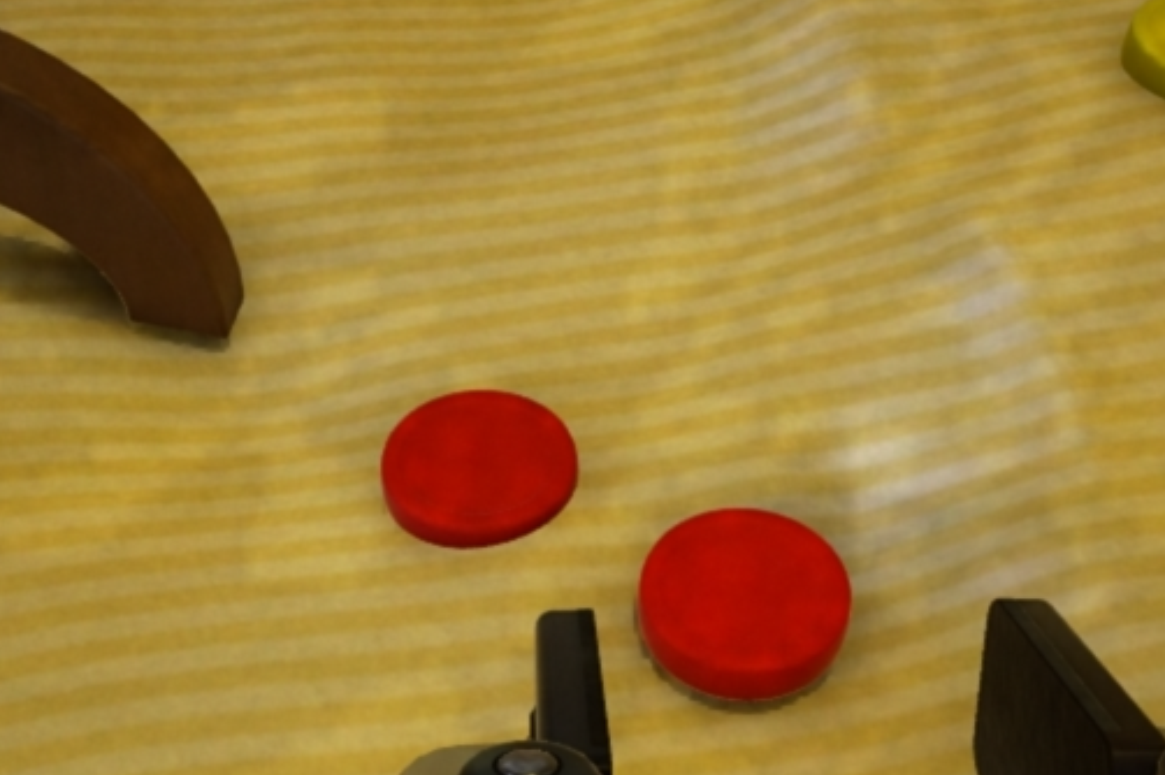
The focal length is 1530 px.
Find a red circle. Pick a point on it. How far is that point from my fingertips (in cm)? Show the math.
Where the fingertips would meet: pixel (784, 674), depth ≈ 17.3 cm
Red circle: pixel (699, 613), depth ≈ 22.6 cm
Forward = object depth − fingertip depth = 22.6 − 17.3 = 5.3 cm
Right of the fingertips ≈ -0.5 cm
Down from the fingertips ≈ -0.5 cm
Total distance = √(forward² + right² + down²) = √(5.3² + (-0.5)² + (-0.5)²) = 5.3 cm
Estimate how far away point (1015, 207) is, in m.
0.270
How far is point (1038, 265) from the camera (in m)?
0.261
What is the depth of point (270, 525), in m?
0.247
